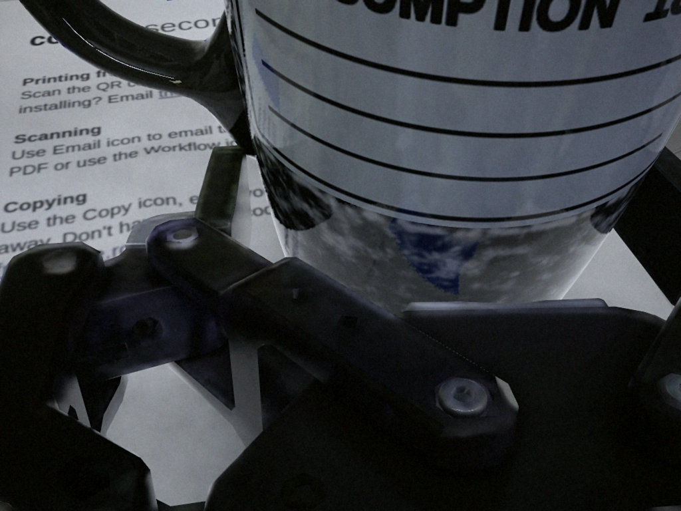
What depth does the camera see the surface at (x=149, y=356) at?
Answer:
113 mm
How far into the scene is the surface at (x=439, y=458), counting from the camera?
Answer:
73 mm
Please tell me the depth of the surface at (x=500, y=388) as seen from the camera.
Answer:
76 mm
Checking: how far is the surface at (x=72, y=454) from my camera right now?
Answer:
74 mm
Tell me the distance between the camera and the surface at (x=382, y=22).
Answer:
83 mm
